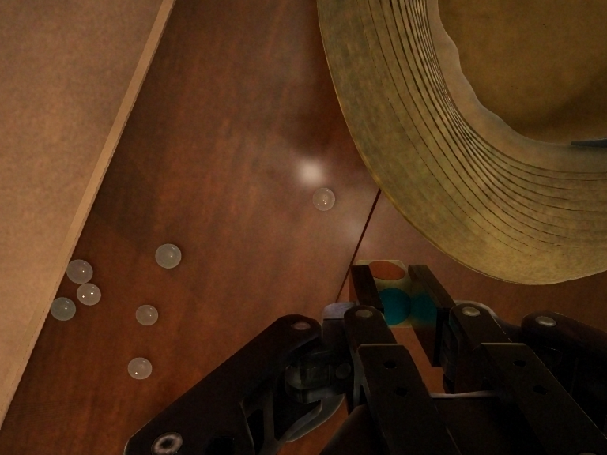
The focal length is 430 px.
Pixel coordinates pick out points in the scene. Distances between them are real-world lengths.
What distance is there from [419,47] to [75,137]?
9.94 inches

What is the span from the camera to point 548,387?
0.277 feet

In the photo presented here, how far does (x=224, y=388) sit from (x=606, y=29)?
0.347 meters

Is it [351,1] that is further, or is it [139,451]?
[351,1]

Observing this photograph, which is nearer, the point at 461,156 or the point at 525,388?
the point at 525,388

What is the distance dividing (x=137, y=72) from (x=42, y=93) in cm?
7.0

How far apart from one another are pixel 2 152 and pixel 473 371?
0.347 m

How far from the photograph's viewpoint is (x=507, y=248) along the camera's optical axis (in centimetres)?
19.8

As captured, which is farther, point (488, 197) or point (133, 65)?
point (133, 65)

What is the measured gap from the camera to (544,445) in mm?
71

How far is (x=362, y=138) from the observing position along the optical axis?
187 millimetres

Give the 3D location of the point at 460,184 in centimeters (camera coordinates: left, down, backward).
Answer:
(-6.8, -1.9, -18.3)

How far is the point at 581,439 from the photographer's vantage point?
71 mm

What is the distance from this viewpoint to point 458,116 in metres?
0.198

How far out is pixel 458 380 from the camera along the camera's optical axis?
11.4cm

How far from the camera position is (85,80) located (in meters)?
0.300

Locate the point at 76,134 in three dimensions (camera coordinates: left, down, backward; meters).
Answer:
(0.165, -0.068, -0.310)
